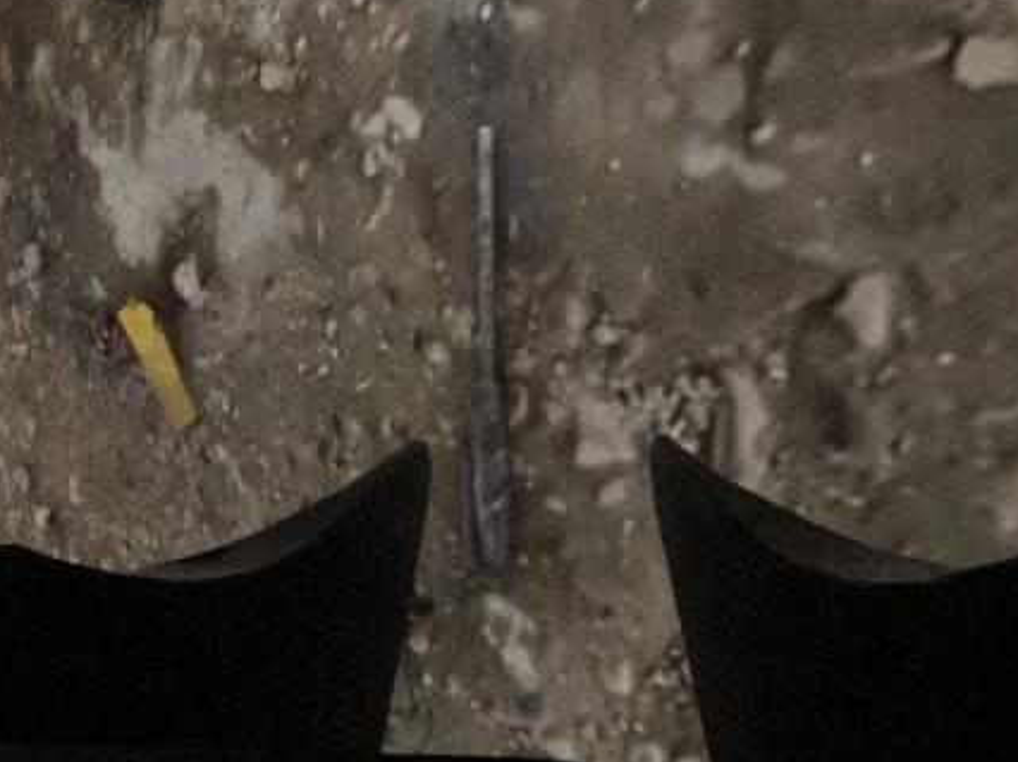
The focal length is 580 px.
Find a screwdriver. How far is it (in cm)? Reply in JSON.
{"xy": [491, 548], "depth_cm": 31.8}
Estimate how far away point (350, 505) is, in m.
0.102
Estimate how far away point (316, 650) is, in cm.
8.6
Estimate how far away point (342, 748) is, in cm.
9.6
